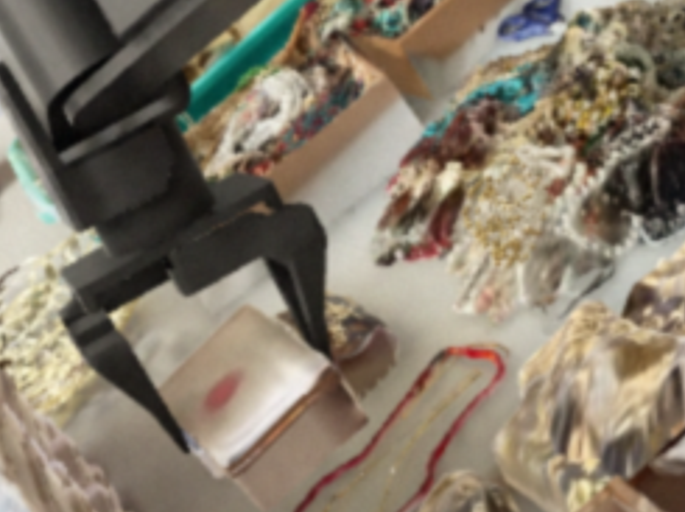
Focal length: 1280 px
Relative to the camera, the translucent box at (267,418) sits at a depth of 56.5 cm.
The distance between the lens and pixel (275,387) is 58.3 cm.
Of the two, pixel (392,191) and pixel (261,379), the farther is pixel (392,191).
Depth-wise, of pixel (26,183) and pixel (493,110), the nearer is pixel (493,110).
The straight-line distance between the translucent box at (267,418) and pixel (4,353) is 70.3 cm.
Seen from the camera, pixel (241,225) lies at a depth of 57.7 cm.
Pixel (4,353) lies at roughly 120.5 cm from the camera.
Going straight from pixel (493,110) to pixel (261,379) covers 40.9 cm.
